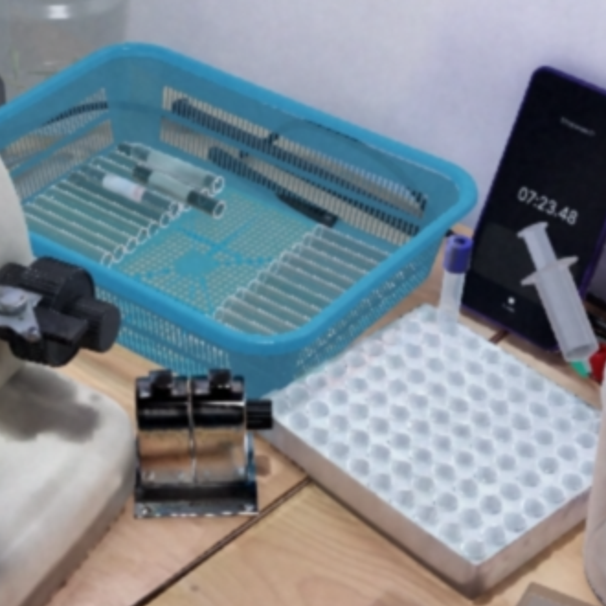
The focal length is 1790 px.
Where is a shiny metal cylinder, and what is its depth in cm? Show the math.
Pixel: (173, 461)
Edges: (203, 374), (203, 517)
Size in pixels = 517 - 374 = 143 px
Physical size ≈ 7.7 cm
Depth = focal length · physical size / size in pixels = 1790 · 7.7 / 143 = 96.4 cm
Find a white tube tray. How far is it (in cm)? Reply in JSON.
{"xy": [465, 450], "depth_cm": 98.5}
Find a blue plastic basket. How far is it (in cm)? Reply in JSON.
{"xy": [256, 357], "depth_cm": 100.1}
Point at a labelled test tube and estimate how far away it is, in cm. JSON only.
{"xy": [190, 171], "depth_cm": 120.6}
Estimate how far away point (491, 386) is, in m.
1.029
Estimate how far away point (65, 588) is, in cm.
93.2
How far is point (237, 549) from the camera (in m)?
0.959
